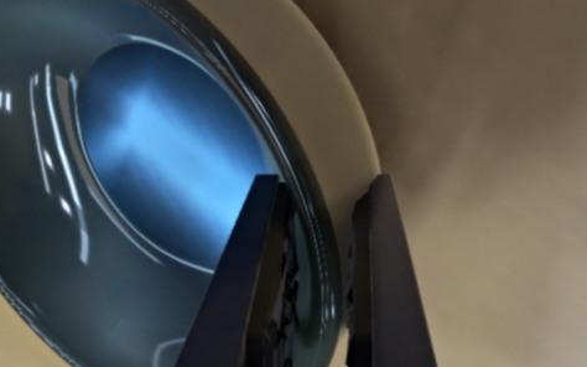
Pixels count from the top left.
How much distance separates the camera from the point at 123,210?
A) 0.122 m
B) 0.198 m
B
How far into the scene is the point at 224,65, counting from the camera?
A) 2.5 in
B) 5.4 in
B
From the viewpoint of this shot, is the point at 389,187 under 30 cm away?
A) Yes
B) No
A
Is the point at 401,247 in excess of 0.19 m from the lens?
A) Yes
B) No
B
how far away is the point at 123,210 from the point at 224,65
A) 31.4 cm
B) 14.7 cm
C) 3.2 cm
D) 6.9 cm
D
